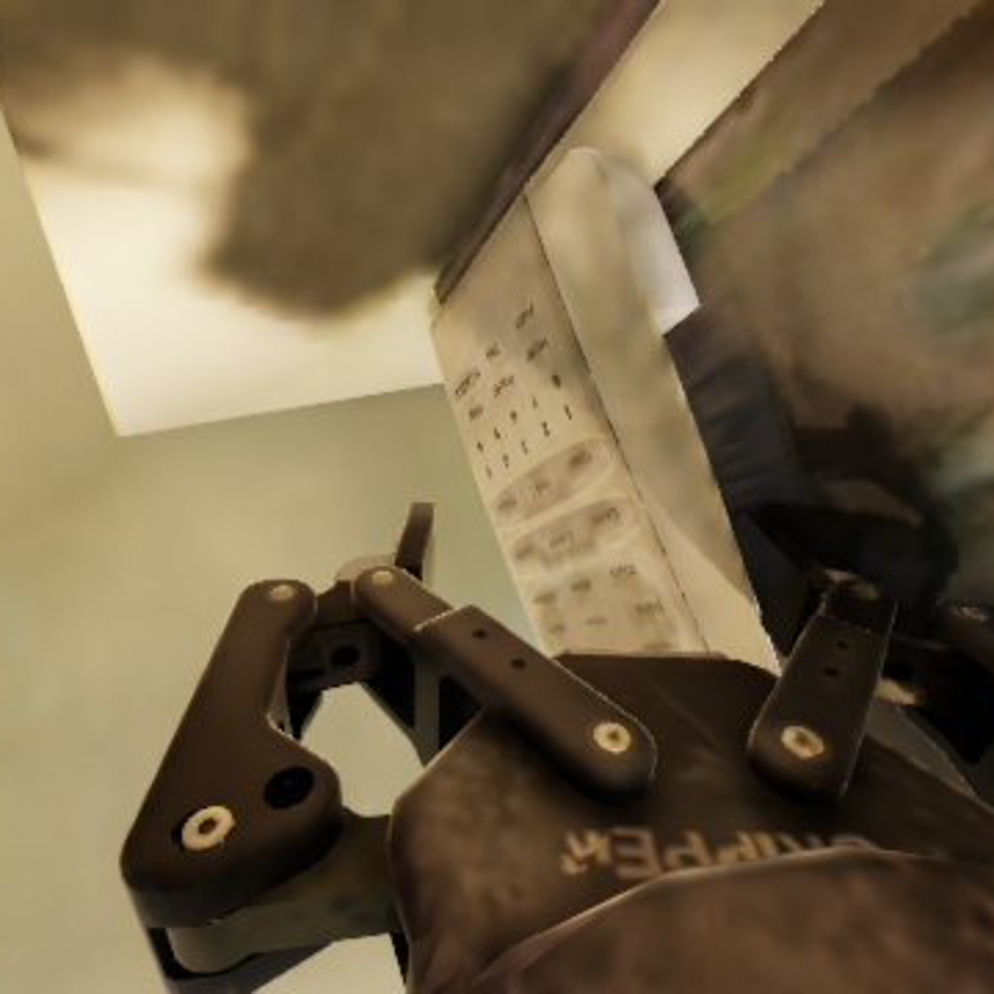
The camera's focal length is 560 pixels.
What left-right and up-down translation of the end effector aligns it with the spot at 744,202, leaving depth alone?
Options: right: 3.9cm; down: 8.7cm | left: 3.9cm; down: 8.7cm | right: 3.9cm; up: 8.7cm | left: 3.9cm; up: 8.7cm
right: 3.9cm; up: 8.7cm
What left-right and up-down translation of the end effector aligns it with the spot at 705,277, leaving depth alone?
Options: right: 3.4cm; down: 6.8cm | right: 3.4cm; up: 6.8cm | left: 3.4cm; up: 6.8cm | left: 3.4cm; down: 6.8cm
right: 3.4cm; up: 6.8cm
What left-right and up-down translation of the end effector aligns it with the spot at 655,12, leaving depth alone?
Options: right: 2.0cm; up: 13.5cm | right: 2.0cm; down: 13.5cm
right: 2.0cm; up: 13.5cm
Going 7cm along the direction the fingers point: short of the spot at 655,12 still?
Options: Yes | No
No
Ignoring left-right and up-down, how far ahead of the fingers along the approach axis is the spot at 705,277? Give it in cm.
1.3cm
